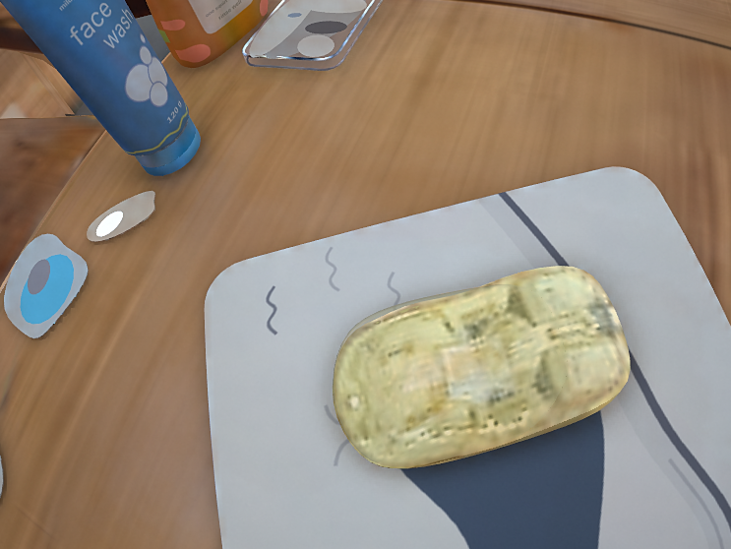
Input: The blue sticker seen at 52,265 nearer to the lens than the clear phone case seen at 339,5?
Output: yes
Input: Going by depth from the camera, is the spot at 288,366 the nearer one relative to the spot at 597,469?
Output: no
Input: How much distance lies between the clear phone case seen at 339,5 and the yellow computer mouse seen at 501,379, point to point?
Output: 11 inches
Input: the yellow computer mouse seen at 501,379 vs the spot at 309,48, which is further away
Output: the spot at 309,48
